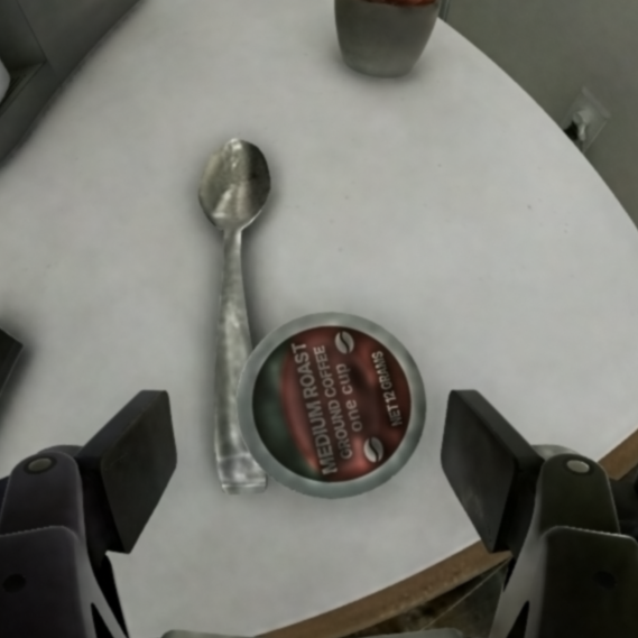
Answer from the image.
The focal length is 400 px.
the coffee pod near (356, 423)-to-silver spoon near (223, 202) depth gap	0.077 metres
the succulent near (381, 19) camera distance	0.172 metres
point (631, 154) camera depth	0.458 metres
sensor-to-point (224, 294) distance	0.148 metres
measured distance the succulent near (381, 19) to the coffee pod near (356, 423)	0.204 metres
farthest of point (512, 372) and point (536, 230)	Point (536, 230)
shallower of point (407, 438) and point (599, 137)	Point (407, 438)
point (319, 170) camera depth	0.185 metres
